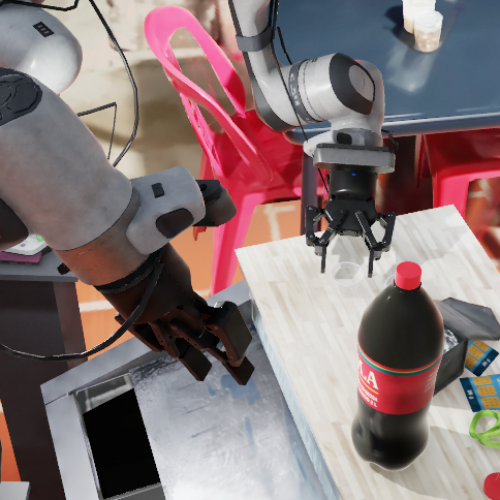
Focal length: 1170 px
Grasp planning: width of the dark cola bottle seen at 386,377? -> To grasp the dark cola bottle seen at 386,377, the gripper must open about 0.10 m.
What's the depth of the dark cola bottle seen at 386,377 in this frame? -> The camera sees the dark cola bottle seen at 386,377 at a depth of 1.40 m.
